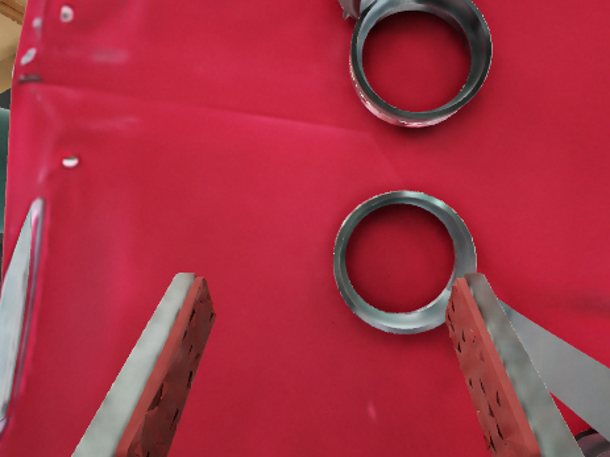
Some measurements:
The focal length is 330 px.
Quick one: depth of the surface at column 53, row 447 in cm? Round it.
21 centimetres
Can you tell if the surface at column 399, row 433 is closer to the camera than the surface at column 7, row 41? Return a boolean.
true
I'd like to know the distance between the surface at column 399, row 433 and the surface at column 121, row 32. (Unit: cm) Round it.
27 centimetres
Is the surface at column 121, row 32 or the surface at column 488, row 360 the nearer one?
the surface at column 488, row 360
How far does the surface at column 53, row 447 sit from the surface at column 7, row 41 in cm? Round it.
86 centimetres
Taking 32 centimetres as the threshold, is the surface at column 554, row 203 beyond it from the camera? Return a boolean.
false
